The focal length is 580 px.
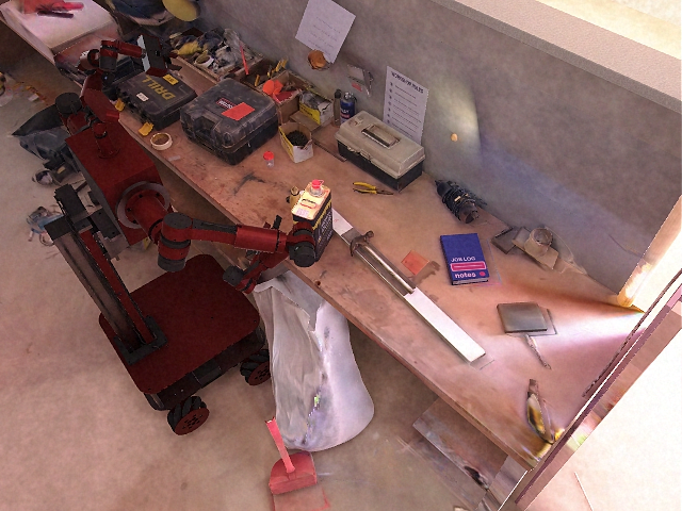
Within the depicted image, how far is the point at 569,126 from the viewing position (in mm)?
1785

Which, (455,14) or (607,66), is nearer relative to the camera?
(607,66)

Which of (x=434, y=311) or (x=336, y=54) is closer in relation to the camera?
(x=434, y=311)

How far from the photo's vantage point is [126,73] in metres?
2.91

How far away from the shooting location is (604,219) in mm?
1901

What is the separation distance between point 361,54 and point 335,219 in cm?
67.1

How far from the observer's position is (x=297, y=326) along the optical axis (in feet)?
7.53

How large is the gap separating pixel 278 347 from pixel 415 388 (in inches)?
28.64

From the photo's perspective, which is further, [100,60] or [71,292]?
[71,292]

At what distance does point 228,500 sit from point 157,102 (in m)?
1.79

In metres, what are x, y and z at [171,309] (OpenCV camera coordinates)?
(-0.783, 0.248, 2.658)

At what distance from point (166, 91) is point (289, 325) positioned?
125.9 cm

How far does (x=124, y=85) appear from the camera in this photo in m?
2.74

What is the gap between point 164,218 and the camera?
167.1 centimetres

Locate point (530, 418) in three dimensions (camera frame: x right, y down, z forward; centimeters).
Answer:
(58.1, 50.2, 177.0)

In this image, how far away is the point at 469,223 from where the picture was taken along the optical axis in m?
2.28

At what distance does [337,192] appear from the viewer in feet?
7.89
